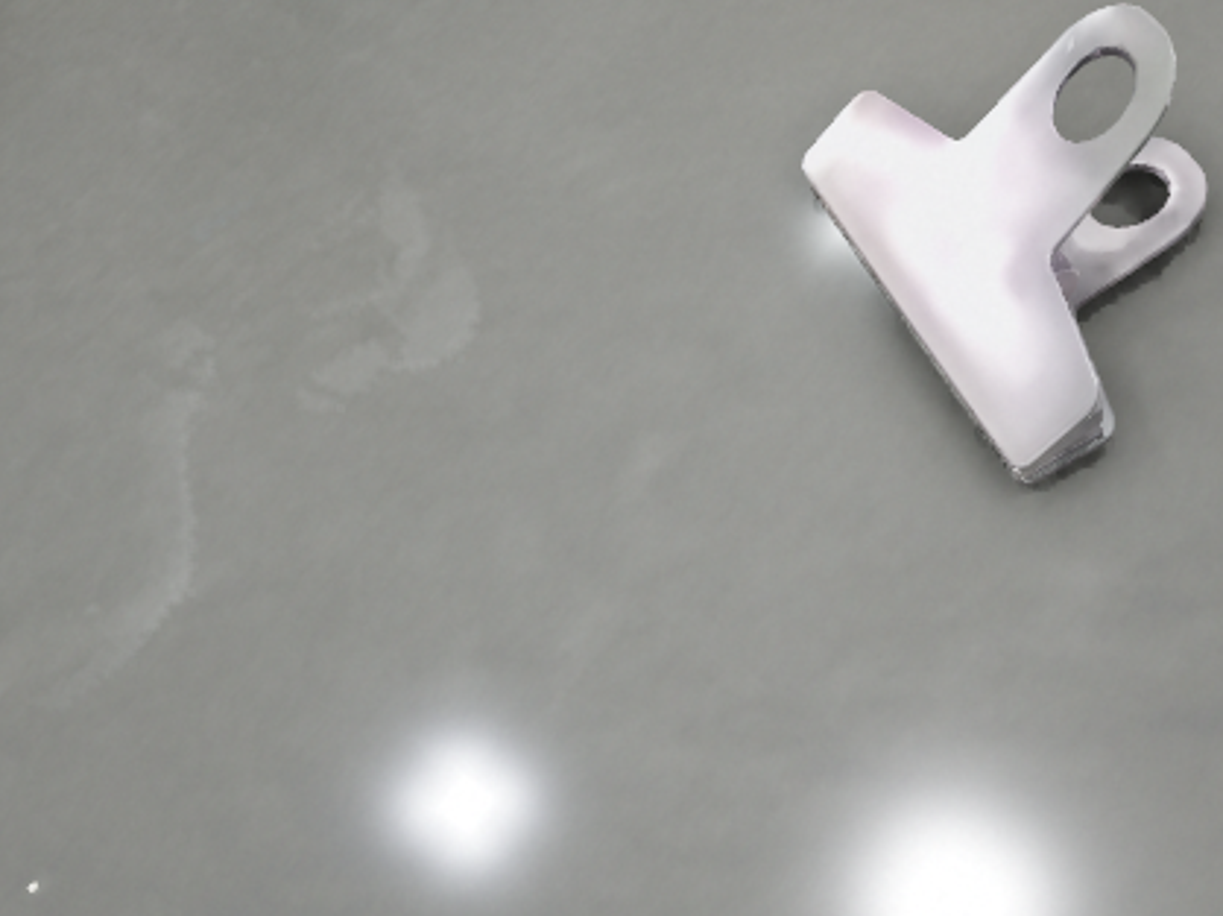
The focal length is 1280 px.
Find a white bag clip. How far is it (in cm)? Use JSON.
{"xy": [1016, 267], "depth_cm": 23.6}
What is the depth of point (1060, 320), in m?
0.23
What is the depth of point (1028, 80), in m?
0.23
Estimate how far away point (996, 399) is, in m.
0.24
